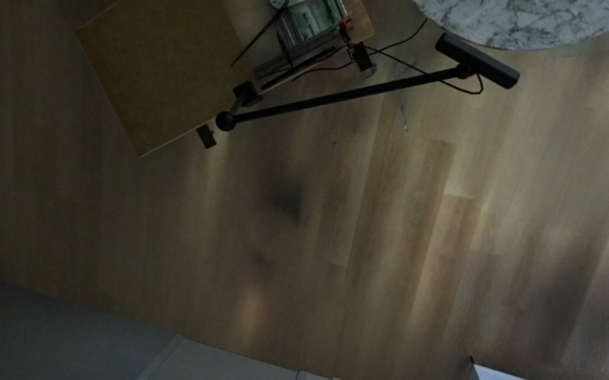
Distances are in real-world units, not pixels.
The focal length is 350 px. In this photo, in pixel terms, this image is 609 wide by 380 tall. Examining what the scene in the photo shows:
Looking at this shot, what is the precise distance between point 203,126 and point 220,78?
77.9cm

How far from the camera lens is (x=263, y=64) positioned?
1346 millimetres

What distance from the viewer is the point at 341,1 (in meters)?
1.248

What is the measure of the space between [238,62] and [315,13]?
1.179ft

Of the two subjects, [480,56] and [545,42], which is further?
[545,42]

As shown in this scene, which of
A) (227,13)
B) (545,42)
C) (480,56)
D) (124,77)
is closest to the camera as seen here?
(480,56)

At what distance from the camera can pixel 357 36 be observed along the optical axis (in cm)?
129.4

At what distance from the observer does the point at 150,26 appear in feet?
4.737

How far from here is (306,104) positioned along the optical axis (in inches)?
33.94

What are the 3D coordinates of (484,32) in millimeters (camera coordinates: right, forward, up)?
(617, 1186, 541)

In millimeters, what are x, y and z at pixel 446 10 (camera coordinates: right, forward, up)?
(490, 1196, 622)

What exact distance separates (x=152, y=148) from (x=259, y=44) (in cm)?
66.4

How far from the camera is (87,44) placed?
151.6 cm

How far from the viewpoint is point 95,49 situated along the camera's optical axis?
1.513m

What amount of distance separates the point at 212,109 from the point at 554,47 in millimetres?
1269

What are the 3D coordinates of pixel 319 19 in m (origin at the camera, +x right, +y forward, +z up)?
(0.056, 1.309, 0.647)

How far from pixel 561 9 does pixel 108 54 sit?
68.45 inches

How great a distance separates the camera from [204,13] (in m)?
1.389

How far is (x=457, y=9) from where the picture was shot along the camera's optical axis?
1188 mm

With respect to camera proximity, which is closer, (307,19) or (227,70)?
(307,19)

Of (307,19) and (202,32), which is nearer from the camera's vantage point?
(307,19)

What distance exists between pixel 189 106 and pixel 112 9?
516mm

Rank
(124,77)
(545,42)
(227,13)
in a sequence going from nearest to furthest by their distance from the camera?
(545,42), (227,13), (124,77)
